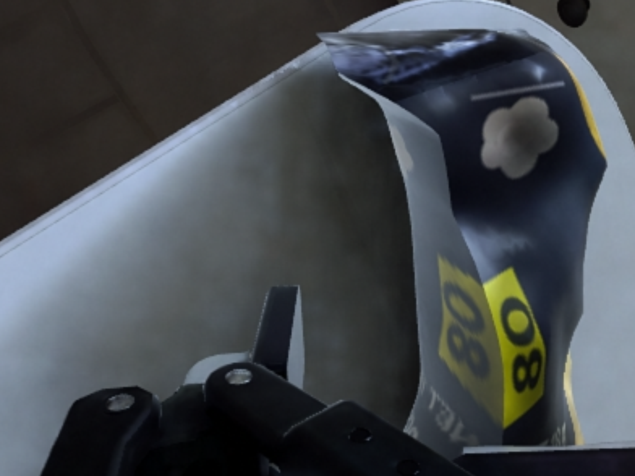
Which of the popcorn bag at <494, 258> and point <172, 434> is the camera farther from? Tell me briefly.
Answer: Farther: the popcorn bag at <494, 258>
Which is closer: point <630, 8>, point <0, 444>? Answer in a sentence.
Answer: That's point <0, 444>.
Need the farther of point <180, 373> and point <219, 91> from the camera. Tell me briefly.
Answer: Point <219, 91>, by depth.
